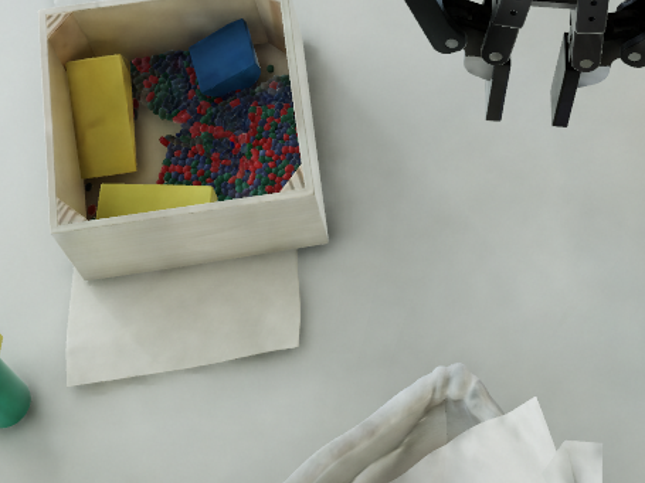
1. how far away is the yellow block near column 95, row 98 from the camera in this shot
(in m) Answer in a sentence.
It's about 0.835 m away.
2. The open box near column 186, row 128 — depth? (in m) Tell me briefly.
0.840 m from the camera.
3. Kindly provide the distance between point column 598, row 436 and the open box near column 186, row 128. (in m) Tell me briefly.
Around 0.280 m, point to point.
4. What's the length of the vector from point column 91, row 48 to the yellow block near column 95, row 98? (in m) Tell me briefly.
0.033 m
